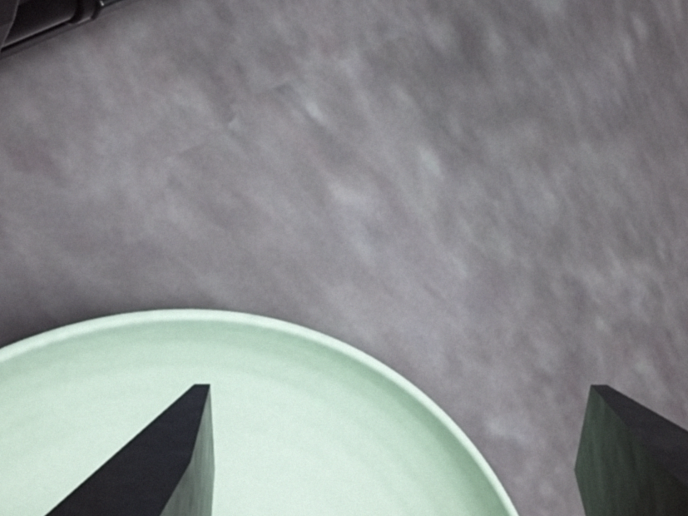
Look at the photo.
Find the distance between pixel (67, 462) and the camera. I need it in cm. Round it.
Answer:
It's about 18 cm away.
Which is further into the scene, pixel (102, 380) or pixel (677, 164)?
Answer:
Pixel (677, 164) is further.
What's the distance from my viewpoint to pixel (250, 166), in cm? Round it.
Answer:
Close to 23 cm.
Find the real distance, not the image one, between pixel (250, 166) and pixel (609, 151). I need it in cm. Round it.
Answer:
roughly 14 cm
Of pixel (659, 464) and pixel (609, 151), which has the smaller depth?
Answer:
Going with pixel (659, 464).
Pixel (517, 227) is how far from the camera, in cm? Round it.
Answer:
About 28 cm from the camera.
